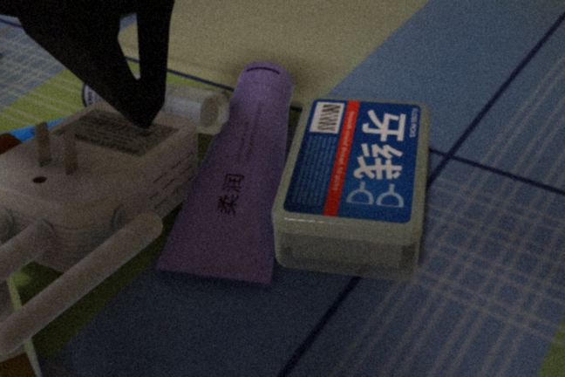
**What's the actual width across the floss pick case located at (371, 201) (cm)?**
about 5.5 cm

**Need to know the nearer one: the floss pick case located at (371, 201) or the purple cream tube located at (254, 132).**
the floss pick case

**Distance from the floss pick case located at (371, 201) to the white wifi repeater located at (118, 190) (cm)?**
about 9.5 cm

